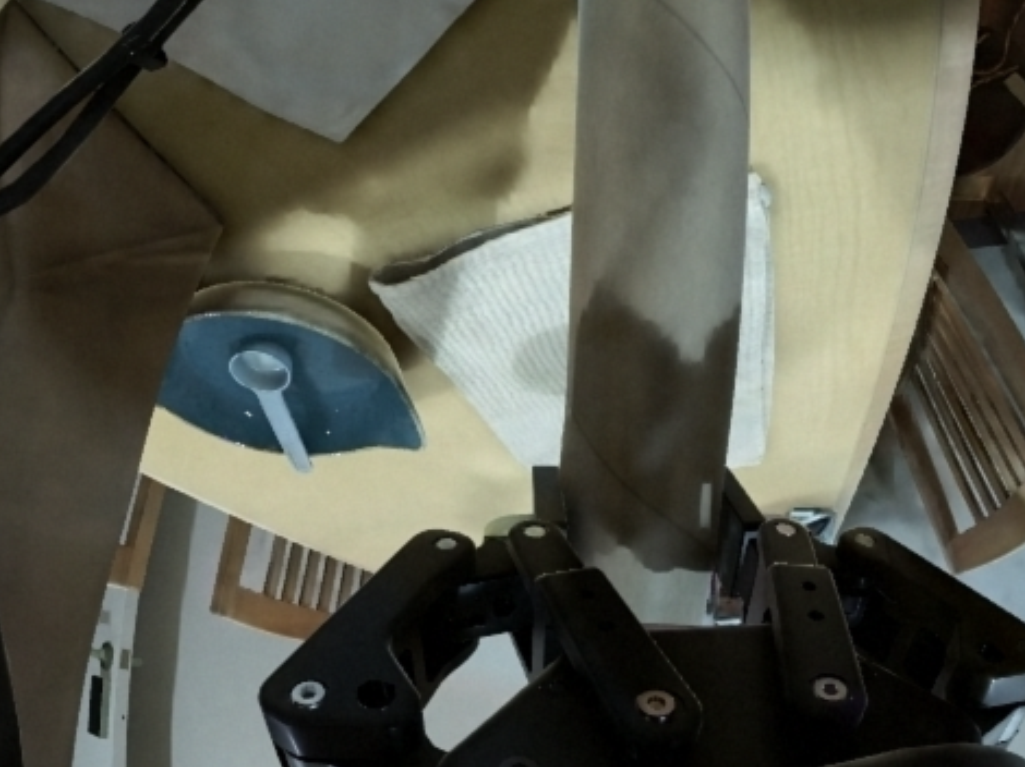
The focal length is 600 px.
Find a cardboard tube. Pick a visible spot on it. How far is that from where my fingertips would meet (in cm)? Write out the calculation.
Where the fingertips would meet: pixel (629, 495), depth ≈ 17.2 cm
Cardboard tube: pixel (611, 480), depth ≈ 13.3 cm
Ahead = object depth - fingertip depth = 13.3 - 17.2 = -3.9 cm
Right of the fingertips ≈ -1.0 cm
Down from the fingertips ≈ -0.8 cm
Total distance = sqrt(ahead^2 + right^2 + down^2) = sqrt((-3.9)^2 + (-1.0)^2 + (-0.8)^2) = 4.1 cm
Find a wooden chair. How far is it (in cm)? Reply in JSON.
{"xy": [949, 351], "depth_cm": 68.3}
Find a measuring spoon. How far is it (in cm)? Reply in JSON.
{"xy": [260, 373], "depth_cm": 36.9}
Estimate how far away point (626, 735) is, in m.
0.067
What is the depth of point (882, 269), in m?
0.314
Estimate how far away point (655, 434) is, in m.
0.129
